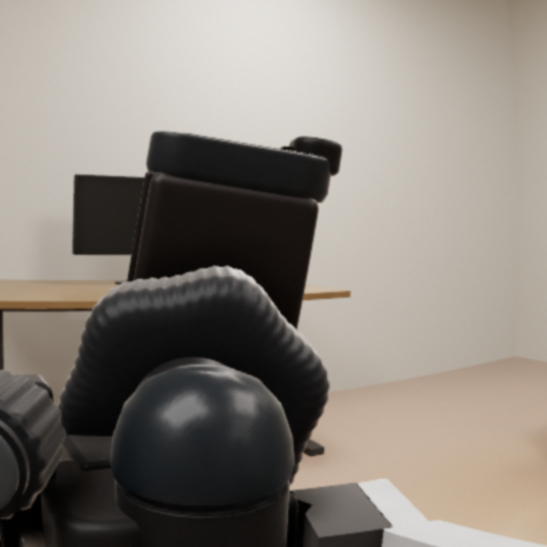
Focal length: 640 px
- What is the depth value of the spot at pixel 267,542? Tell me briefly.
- 7.4 centimetres from the camera.
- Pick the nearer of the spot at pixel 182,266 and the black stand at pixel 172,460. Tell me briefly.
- Going with the black stand at pixel 172,460.
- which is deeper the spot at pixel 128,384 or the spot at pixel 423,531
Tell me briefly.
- The spot at pixel 128,384 is the more distant one.
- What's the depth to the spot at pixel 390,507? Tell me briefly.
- Estimated at 8.0 centimetres.
